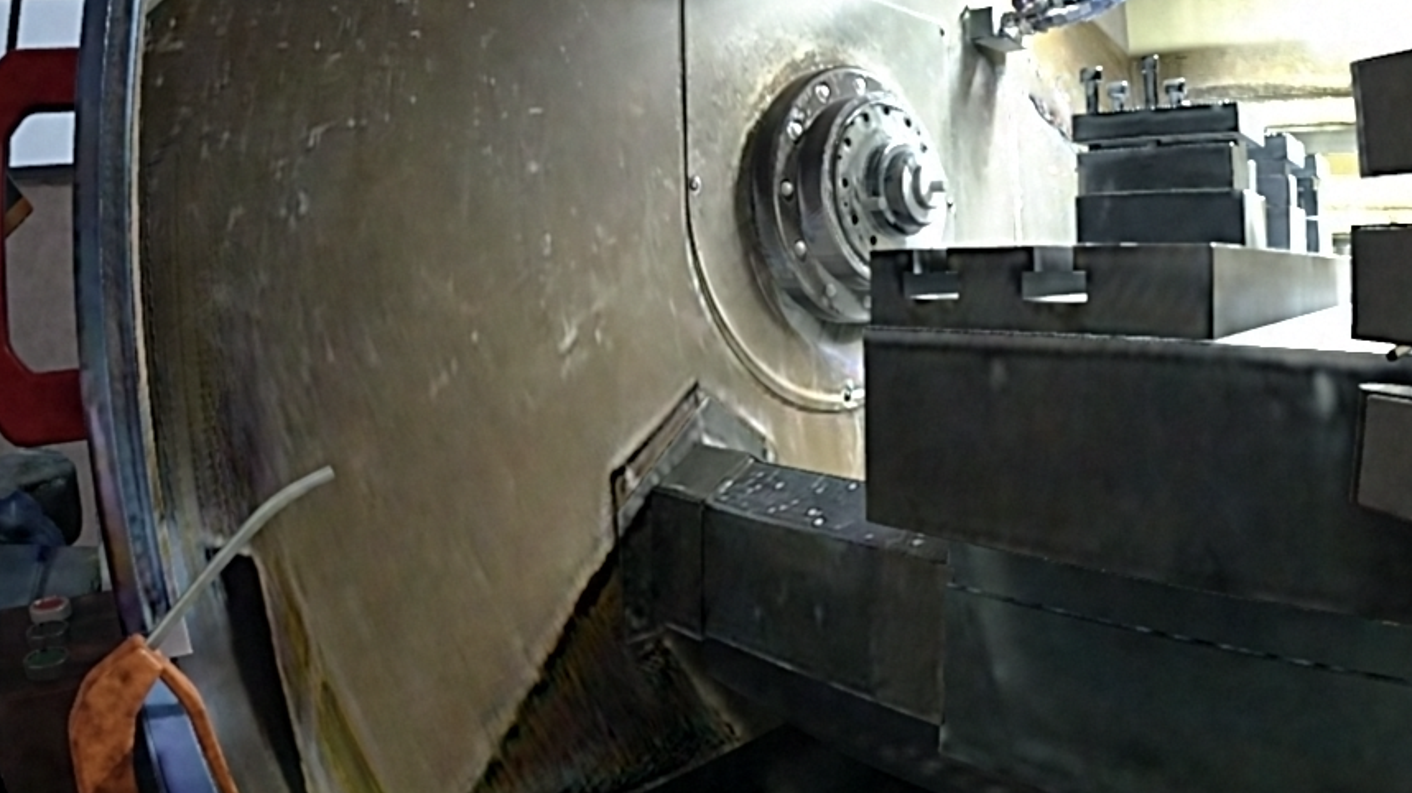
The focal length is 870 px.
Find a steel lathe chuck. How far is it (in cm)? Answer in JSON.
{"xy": [849, 191], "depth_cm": 59.4}
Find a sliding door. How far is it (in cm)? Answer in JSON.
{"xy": [28, 422], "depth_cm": 29.8}
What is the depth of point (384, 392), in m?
0.425
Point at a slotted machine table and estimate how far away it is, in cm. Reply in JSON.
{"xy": [1286, 283], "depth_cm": 31.0}
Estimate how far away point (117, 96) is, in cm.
27.8
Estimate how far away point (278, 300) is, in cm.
38.0
